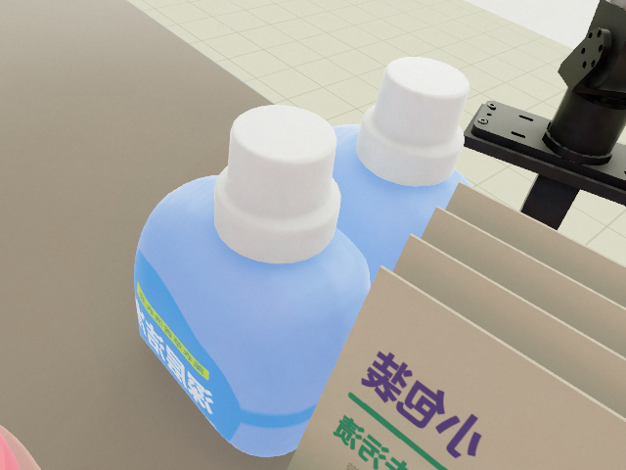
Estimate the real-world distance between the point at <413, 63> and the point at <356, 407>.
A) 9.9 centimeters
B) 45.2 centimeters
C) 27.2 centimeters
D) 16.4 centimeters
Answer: D
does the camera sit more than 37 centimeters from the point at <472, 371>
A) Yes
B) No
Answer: B
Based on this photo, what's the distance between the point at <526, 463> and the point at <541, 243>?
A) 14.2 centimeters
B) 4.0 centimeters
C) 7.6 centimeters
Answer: C
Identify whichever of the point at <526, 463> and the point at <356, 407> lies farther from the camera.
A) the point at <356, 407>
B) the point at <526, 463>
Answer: A
